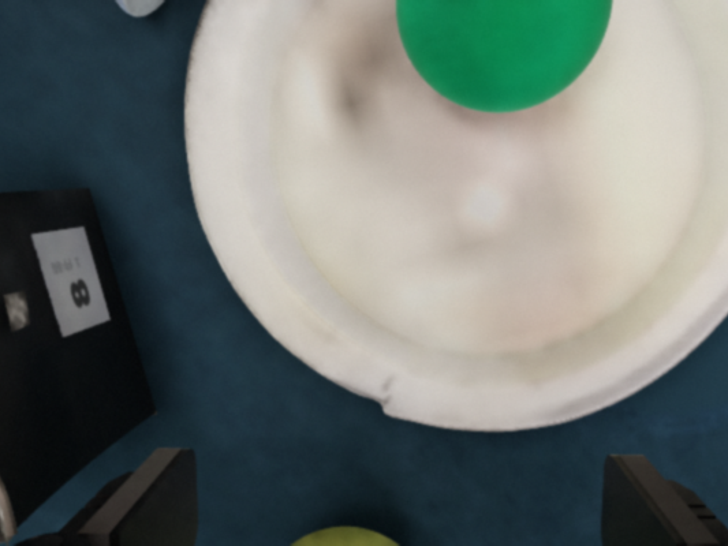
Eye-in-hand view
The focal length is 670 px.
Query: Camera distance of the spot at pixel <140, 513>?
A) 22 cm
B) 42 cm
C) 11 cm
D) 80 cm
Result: C
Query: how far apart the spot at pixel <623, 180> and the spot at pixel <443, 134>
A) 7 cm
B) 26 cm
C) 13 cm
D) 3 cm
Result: A
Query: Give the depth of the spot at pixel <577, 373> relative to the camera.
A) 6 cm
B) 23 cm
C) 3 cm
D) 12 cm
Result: B
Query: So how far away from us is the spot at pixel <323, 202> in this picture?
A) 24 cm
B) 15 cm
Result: A
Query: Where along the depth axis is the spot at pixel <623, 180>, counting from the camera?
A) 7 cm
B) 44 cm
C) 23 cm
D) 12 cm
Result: C
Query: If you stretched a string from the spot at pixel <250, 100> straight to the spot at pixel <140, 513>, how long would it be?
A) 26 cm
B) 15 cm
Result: B
